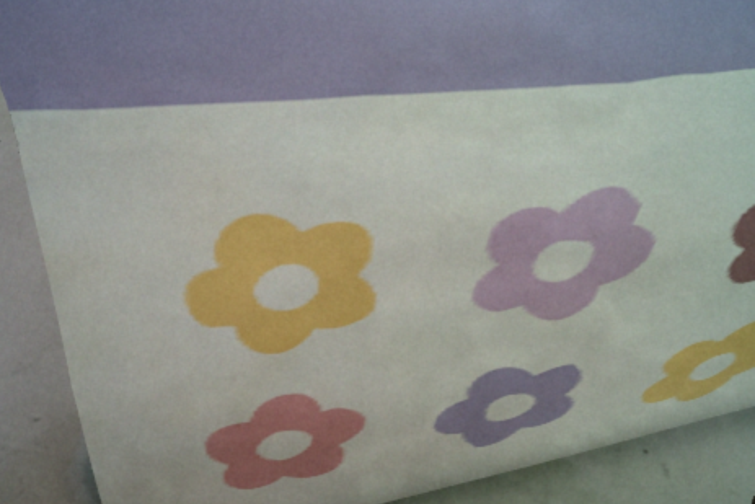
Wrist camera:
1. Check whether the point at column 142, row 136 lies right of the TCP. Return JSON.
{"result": false}
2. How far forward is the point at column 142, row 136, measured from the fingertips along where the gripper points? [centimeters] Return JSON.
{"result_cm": 3.8}
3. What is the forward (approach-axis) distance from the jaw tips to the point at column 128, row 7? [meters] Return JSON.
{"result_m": 0.034}
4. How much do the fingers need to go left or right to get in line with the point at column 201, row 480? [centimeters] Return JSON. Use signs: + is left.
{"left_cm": 2.7}
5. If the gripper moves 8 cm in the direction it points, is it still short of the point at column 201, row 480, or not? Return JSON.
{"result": false}
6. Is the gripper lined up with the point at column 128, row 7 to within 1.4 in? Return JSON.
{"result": false}
